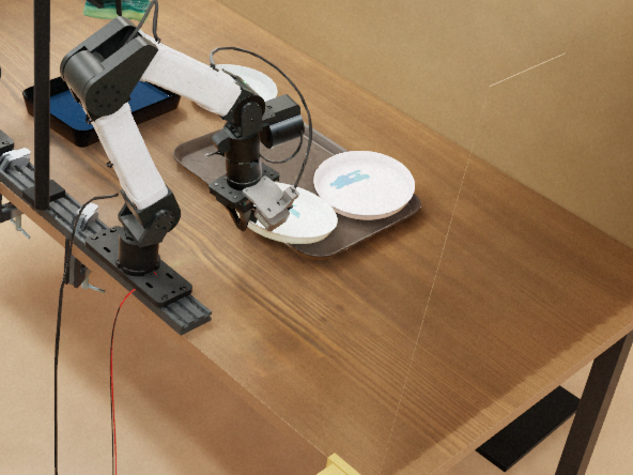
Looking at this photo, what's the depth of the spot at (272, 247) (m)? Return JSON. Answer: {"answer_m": 2.01}
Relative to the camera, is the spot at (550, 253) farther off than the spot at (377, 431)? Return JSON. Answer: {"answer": true}
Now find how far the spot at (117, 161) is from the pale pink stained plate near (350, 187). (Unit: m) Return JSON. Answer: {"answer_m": 0.56}
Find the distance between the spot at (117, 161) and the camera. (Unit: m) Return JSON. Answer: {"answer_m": 1.71}
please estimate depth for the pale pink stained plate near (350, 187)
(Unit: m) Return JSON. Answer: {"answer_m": 2.15}
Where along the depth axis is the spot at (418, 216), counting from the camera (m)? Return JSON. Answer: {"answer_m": 2.13}
